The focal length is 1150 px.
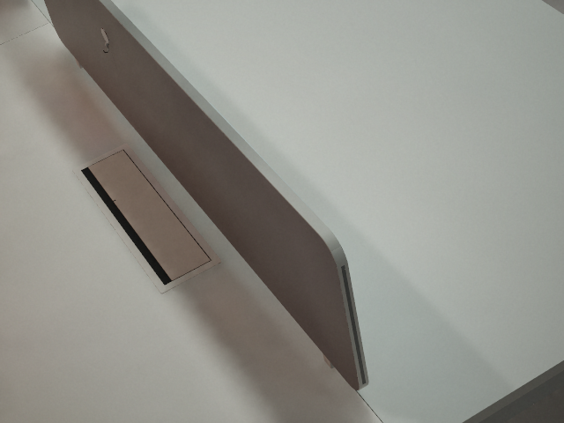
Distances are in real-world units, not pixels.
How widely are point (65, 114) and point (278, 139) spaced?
46.3 centimetres

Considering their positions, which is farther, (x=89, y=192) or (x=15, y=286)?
(x=89, y=192)

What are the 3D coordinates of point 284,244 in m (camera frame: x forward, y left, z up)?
(1.663, -0.003, -0.048)

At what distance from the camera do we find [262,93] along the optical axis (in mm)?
2277

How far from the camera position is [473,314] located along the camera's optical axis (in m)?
1.80

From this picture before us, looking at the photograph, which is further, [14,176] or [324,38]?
[324,38]

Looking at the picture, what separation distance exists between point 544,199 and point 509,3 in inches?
22.79

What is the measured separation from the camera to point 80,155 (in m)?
2.23

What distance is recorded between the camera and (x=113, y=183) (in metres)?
2.15

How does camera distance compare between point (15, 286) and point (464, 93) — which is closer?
point (15, 286)

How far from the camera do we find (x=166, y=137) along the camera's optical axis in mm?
2012

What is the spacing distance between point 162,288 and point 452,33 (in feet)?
2.71

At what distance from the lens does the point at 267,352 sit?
1809 mm

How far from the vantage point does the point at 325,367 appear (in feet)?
5.81

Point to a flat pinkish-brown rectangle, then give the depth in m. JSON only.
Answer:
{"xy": [176, 239], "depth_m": 2.020}

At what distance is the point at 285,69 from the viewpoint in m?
2.32

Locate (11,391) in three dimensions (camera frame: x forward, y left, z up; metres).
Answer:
(1.835, 0.432, -0.287)

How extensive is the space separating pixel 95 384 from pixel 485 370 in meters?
0.61
